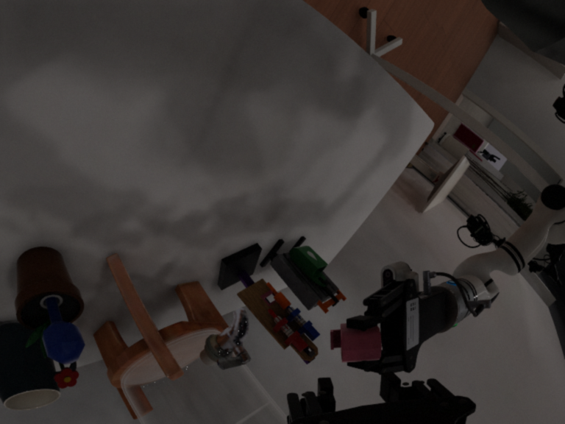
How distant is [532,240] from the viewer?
336mm

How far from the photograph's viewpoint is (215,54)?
190 millimetres

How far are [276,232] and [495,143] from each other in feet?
3.77

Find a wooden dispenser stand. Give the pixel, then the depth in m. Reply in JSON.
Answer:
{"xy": [208, 314], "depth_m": 0.383}

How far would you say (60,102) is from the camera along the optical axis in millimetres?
135

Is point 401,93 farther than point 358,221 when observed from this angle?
No

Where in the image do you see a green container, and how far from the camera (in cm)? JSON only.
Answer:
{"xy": [313, 262], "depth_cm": 50.8}

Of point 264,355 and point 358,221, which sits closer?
point 264,355

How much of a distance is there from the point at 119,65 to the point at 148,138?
6.8 cm

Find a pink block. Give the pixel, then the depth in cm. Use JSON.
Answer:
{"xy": [368, 345], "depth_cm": 18.3}

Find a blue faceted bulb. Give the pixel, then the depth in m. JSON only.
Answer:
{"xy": [68, 349], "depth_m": 0.148}

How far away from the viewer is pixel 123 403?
1.223ft

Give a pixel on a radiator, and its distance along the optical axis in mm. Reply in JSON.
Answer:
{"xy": [293, 281], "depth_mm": 496}

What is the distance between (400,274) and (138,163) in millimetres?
351

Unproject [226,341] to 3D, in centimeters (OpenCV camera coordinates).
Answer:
(-5.7, 13.3, 26.7)

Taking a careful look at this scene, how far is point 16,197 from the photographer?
14.7cm

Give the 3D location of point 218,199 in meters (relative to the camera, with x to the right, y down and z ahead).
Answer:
(-0.075, -0.014, 0.322)

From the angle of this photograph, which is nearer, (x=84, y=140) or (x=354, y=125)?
(x=84, y=140)

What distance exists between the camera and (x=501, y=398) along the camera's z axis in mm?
802

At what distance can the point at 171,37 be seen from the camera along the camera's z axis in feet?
0.52

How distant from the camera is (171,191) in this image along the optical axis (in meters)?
0.26

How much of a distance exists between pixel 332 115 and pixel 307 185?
127mm
